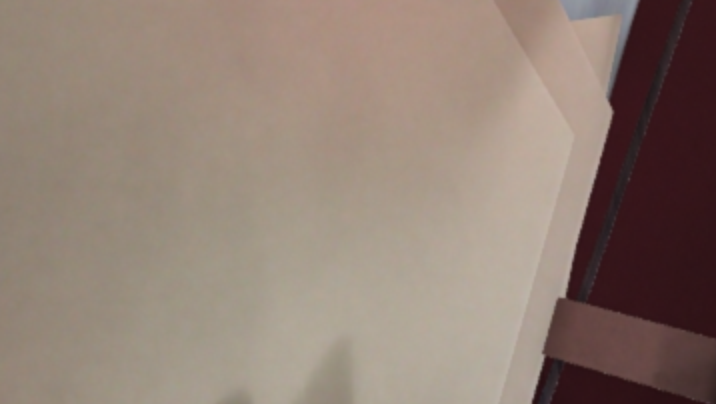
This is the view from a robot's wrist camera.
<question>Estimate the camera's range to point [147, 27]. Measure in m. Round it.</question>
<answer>0.09 metres</answer>
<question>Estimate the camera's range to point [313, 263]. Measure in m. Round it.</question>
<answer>0.13 metres</answer>
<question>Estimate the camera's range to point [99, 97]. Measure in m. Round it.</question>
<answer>0.08 metres</answer>
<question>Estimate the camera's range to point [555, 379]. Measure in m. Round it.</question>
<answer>0.37 metres</answer>
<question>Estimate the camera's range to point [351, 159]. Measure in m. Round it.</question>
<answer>0.13 metres</answer>
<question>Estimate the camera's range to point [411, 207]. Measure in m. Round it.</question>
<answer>0.16 metres</answer>
